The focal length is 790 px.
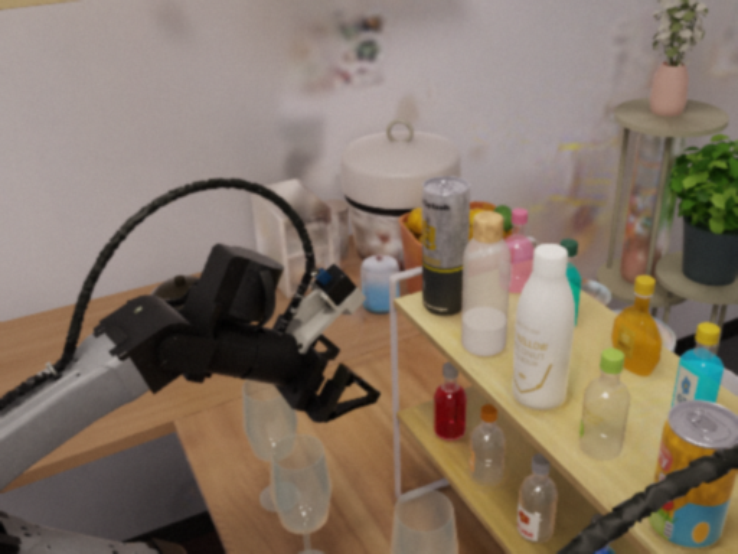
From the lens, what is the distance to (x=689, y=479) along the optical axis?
1.002 ft

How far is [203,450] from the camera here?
124.0cm

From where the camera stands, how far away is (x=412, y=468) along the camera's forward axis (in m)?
1.190

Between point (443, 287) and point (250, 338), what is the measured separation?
0.233m

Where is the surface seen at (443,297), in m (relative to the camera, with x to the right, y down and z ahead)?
(0.085, 0.024, 0.901)

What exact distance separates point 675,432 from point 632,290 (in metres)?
1.654

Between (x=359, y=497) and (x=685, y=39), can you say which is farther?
(x=685, y=39)

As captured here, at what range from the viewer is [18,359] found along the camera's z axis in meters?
1.477

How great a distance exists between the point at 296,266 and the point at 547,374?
0.961 metres

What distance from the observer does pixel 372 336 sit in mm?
1499

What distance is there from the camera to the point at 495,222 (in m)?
0.775

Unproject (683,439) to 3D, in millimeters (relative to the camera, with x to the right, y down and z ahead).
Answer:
(228, 117, 572)

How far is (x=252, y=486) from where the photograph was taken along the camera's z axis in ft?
3.832

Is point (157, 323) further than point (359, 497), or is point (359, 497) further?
point (359, 497)

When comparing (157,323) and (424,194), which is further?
(424,194)

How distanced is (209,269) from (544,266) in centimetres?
31.6

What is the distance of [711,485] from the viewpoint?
0.578 metres
